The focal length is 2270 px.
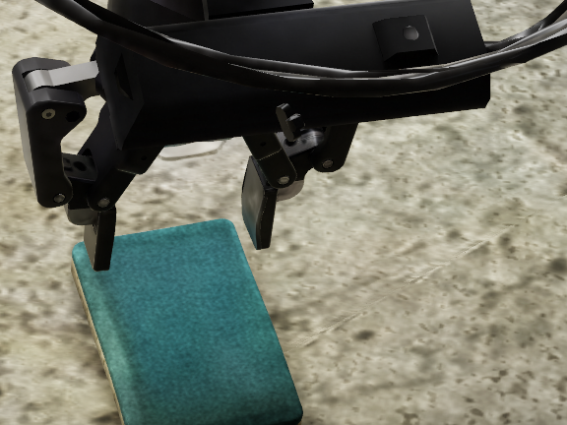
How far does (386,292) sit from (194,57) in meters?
0.433

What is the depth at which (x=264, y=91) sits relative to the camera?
2.508 ft

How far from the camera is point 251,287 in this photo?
1.007m

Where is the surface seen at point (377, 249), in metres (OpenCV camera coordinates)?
(0.044, 0.017, 1.056)

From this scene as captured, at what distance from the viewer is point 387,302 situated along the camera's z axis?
1033mm

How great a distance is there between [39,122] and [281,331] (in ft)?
0.659

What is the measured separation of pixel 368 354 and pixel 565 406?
8.9cm

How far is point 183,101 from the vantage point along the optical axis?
75.6 cm

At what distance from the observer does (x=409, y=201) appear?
108.1 cm

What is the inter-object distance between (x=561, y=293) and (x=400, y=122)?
130mm

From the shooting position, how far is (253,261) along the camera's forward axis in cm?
104.3

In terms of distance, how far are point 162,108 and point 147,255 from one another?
26.7 centimetres

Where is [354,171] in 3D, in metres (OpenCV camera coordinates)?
(0.034, -0.020, 1.092)

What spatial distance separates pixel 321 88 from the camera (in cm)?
62.0

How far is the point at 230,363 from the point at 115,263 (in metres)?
0.075

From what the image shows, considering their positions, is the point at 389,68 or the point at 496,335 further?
the point at 496,335

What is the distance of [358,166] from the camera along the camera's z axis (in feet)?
3.591

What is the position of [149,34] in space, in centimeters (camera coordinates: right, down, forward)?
(-3.7, -4.9, 62.1)

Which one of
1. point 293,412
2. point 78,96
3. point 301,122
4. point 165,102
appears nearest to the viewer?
point 301,122

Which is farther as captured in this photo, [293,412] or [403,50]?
[293,412]

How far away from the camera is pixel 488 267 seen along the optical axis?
105.6 cm

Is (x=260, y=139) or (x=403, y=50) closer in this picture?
(x=403, y=50)

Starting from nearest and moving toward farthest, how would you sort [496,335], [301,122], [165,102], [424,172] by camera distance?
[301,122] → [165,102] → [496,335] → [424,172]
